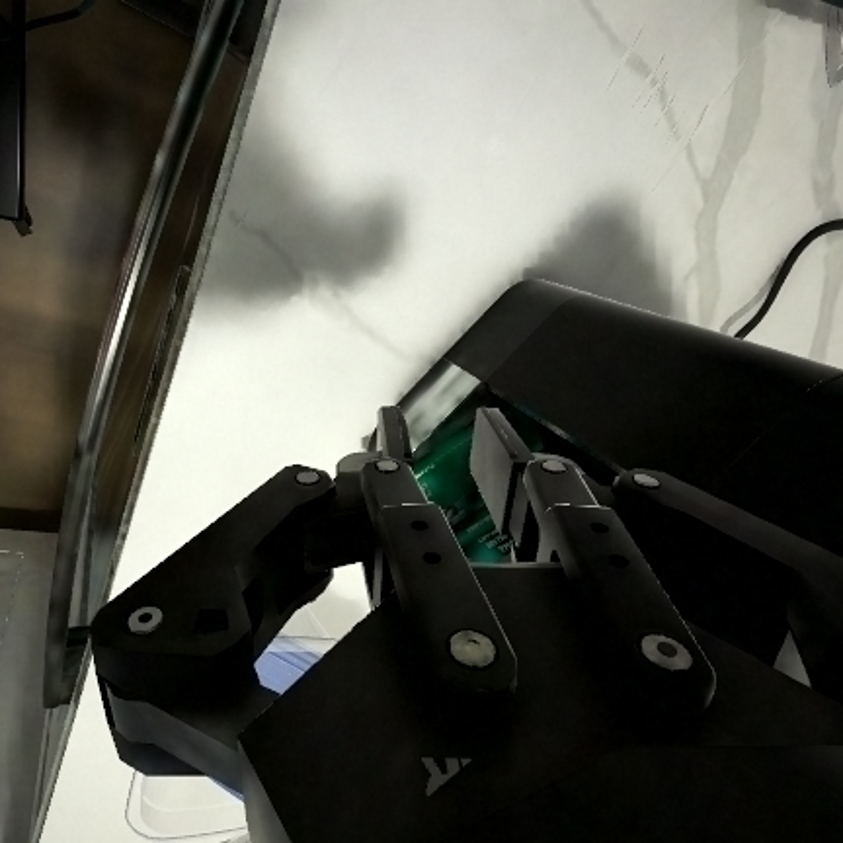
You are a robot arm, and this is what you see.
The end effector points straight at the point at (590, 112) after shifting 10.7 centimetres right and 10.5 centimetres up.
Distance from the claw tips to the point at (748, 69) is estimated at 33.6 centimetres.
The sideways and vertical offset from the gripper's axis to the point at (812, 16) is 25.0 centimetres right and 15.8 centimetres up.
The approach depth from the fingertips to the point at (812, 16) is about 23.9 centimetres.
The estimated depth of the point at (590, 112) from the camera is 30.0 centimetres.
